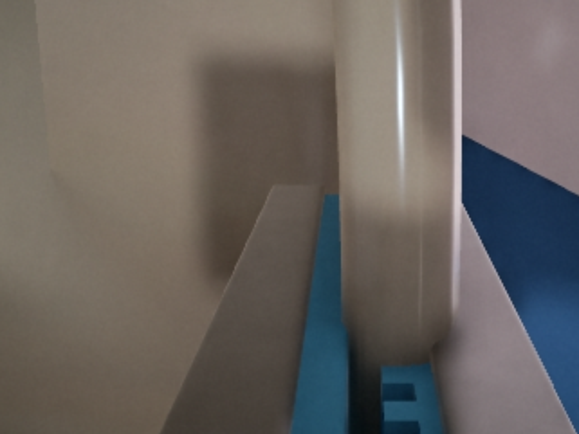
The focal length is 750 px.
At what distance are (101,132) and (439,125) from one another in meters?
0.124

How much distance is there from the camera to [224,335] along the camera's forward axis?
0.051 m

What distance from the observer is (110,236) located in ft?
0.539

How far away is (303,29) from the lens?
0.135m

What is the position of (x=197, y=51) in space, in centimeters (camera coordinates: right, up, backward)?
(-1.7, 3.2, -14.6)

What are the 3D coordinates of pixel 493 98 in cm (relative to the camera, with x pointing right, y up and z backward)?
(4.2, 2.5, -15.1)

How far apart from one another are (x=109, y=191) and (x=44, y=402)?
0.057 meters

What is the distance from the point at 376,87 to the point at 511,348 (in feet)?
0.062

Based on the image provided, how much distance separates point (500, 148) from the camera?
5.99 inches

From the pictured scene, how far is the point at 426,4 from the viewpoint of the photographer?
44 mm

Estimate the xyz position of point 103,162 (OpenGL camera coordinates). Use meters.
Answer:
(-0.038, 0.011, -0.161)

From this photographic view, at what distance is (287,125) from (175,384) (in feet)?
0.209

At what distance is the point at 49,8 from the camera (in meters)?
0.158

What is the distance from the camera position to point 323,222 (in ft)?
0.240

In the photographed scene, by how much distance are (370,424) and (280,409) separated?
1.1 centimetres

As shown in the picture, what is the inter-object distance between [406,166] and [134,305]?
0.128m

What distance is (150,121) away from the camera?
154 mm

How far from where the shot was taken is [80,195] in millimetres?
165
